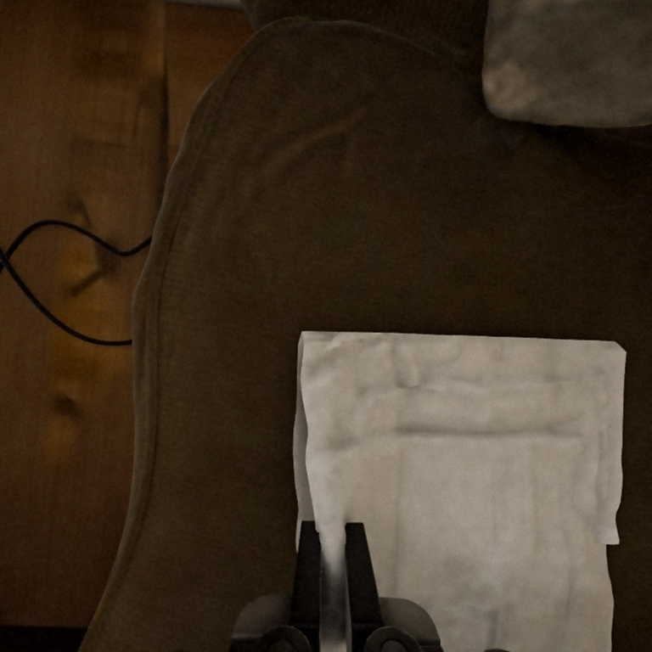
From where this photo was taken, how far away is the spot at pixel (328, 524)? Tell me briefly. Answer: Estimated at 9 cm.
Length of the straight line joining the spot at pixel (328, 524) and the spot at pixel (184, 150)? Tell me briefly. Answer: ~19 cm
The spot at pixel (33, 211): how much farther than the spot at pixel (579, 4)? Tell me briefly. Answer: It's 54 cm farther away.
distance camera the spot at pixel (184, 150)
Tell me briefly. Answer: About 16 cm.
What's the z-distance of the spot at pixel (471, 227) from the camera? Tell me briefly. Answer: About 17 cm from the camera.
